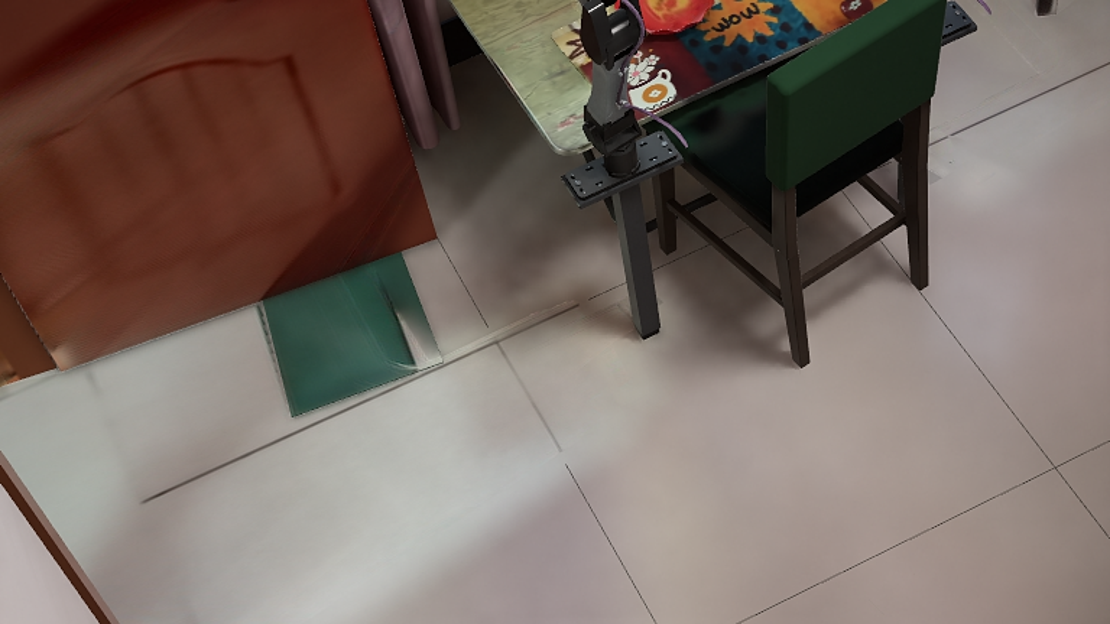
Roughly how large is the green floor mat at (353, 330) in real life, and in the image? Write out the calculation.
Real size: about 31.7 cm
Opposite edges: (277, 358), (421, 307)
Apparent size = sqrt((421 - 277)^2 + (358 - 307)^2) = 153 px
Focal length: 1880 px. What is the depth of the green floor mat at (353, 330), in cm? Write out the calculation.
Depth = focal length * real size / apparent size = 1880 * 31.7 / 153 = 389.5 cm
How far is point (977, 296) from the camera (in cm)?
376.0
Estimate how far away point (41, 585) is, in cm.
264.4
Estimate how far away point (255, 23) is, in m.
3.414
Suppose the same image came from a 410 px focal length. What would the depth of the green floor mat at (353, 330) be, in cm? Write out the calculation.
Depth = focal length * real size / apparent size = 410 * 31.7 / 153 = 84.9 cm
